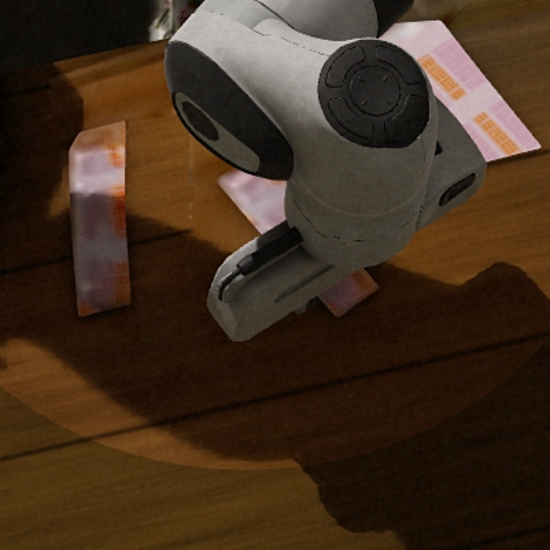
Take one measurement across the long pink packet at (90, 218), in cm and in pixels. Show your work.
Actual size ≈ 3.7 cm
Edge pixels: (70, 219), (124, 217)
Size in the image = sqrt((124 - 70)^2 + (219 - 217)^2) = 54 px
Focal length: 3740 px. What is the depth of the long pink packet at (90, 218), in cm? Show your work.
Distance = focal length * actual size / size in the image = 3740 * 3.7 / 54 = 256.3 cm
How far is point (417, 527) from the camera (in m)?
2.443
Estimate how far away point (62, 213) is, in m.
2.562
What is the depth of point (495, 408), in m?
2.489
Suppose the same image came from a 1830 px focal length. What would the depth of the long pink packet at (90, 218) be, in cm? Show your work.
Distance = focal length * actual size / size in the image = 1830 * 3.7 / 54 = 125.4 cm
